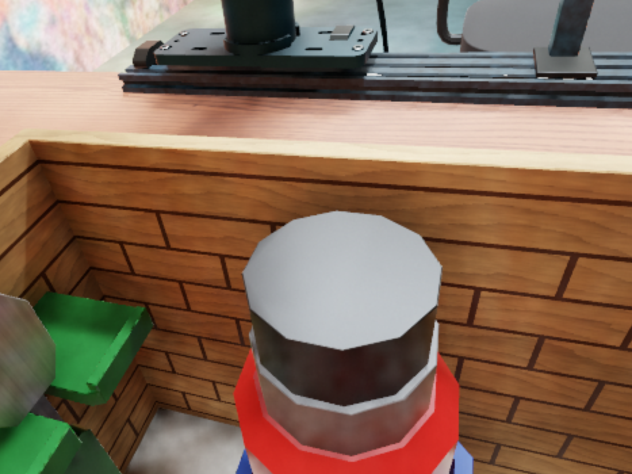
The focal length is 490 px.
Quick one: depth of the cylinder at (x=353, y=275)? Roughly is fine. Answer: 8 cm
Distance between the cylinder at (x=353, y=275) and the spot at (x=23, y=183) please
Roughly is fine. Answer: 9 cm
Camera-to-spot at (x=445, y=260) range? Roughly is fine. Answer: 11 cm
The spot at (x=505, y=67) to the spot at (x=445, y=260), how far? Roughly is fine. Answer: 36 cm
